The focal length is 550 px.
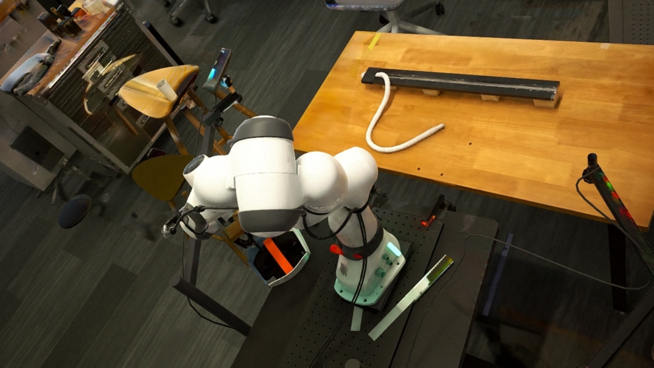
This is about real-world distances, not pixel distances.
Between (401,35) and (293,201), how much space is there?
1.333 metres

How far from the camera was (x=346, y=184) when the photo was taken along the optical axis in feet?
3.630

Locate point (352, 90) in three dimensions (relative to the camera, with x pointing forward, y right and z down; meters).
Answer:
(2.041, 0.094, -0.348)

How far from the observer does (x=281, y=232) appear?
968 millimetres

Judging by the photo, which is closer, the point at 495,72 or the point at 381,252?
the point at 381,252

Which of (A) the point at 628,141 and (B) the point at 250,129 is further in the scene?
(A) the point at 628,141

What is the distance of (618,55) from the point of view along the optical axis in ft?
5.365

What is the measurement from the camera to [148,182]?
2647 millimetres

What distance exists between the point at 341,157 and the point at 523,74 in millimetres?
819

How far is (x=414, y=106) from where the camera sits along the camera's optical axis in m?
1.865

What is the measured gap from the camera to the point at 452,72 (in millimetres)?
1880

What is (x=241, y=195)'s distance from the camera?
953 millimetres

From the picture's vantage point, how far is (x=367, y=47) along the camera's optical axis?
7.045 feet

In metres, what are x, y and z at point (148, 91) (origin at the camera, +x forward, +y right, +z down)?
(2.652, -0.866, -0.447)

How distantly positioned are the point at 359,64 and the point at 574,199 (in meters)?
0.987

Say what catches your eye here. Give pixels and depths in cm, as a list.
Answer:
- stool (147, 91): 265.5 cm
- white rope (429, 132): 175.2 cm
- black grooved bar (433, 85): 180.6 cm
- headset (264, 269): 163.9 cm

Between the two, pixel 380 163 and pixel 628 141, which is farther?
pixel 380 163

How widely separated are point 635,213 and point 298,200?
897 millimetres
